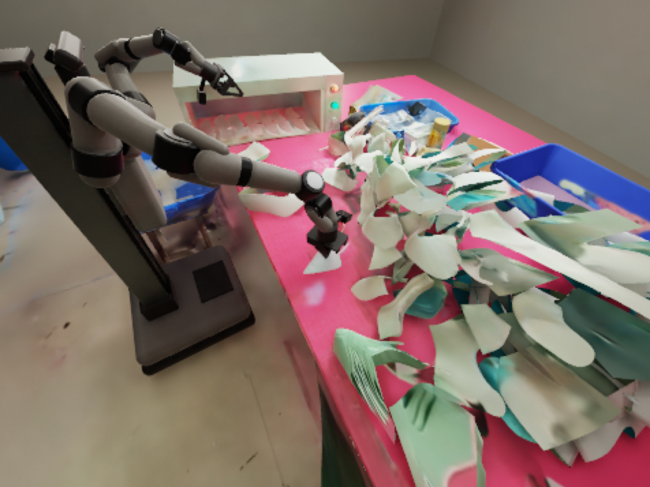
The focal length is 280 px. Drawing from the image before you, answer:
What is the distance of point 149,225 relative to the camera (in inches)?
38.11

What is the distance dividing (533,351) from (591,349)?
9.5 cm

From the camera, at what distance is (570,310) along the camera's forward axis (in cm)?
60.5

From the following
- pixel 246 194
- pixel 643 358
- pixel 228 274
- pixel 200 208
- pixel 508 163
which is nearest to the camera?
pixel 643 358

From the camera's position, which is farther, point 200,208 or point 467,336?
point 200,208

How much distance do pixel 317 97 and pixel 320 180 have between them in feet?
2.577

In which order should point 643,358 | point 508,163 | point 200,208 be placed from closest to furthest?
point 643,358 < point 508,163 < point 200,208

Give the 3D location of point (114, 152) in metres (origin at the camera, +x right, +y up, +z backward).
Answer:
(-0.501, 0.224, -0.675)

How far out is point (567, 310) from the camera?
606mm

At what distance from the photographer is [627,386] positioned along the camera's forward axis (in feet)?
1.783

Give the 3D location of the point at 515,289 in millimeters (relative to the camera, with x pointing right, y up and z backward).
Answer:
(421, -97, -622)

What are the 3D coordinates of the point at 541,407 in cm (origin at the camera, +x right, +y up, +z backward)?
(41.8, -30.9, -56.7)

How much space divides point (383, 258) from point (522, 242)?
32.6 cm

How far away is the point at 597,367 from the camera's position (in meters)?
0.572

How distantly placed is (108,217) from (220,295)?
0.615 m

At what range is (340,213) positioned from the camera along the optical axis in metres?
0.814

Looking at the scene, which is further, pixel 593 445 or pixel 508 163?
pixel 508 163

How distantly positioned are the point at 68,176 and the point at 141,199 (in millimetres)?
173

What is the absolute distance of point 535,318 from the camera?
59.4 cm

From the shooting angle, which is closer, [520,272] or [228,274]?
[520,272]

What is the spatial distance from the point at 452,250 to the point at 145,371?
4.346 ft

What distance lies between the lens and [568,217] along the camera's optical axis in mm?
696

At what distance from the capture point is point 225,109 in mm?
1386
